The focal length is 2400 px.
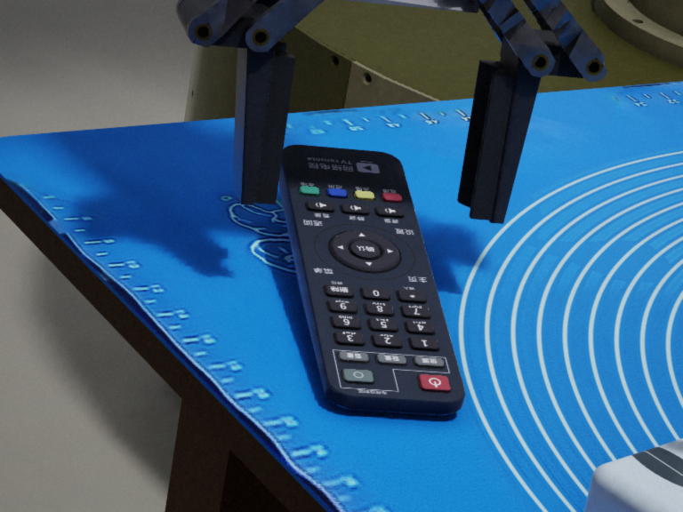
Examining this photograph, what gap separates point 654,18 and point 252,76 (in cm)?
62.9

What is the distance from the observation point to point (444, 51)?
4.421 feet

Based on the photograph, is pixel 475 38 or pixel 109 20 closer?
pixel 475 38

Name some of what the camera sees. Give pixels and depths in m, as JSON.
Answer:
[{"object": "black remote control", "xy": [339, 227], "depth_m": 0.868}]

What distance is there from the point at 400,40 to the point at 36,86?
831 mm

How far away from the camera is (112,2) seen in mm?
2348

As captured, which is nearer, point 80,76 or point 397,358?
point 397,358

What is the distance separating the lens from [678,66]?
4.550 feet

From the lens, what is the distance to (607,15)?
1429 mm

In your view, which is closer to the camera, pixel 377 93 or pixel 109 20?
pixel 377 93

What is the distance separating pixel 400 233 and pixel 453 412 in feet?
0.322

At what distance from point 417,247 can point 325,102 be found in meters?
0.473

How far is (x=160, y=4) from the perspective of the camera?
2.365 meters

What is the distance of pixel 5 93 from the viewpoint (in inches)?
82.64

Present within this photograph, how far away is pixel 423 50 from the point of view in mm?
1343

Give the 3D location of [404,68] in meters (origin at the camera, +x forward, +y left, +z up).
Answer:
(1.313, -0.034, 0.103)

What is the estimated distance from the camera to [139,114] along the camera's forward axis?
6.909ft

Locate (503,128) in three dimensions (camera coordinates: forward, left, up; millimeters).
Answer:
(853, -58, 45)
